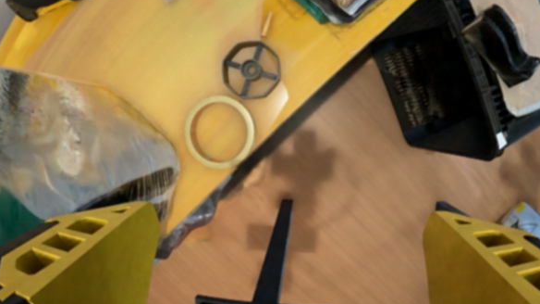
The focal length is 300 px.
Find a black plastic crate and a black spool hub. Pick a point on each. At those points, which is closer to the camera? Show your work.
Black plastic crate: pixel (485, 114), depth ≈ 51.0 cm
Black spool hub: pixel (227, 62), depth ≈ 36.2 cm
Comparison: 36.2 < 51.0
Closer to the camera: black spool hub
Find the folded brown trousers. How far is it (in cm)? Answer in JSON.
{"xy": [332, 6], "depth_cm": 32.6}
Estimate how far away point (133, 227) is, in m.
0.08
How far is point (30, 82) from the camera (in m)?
0.22
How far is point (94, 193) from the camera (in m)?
0.20
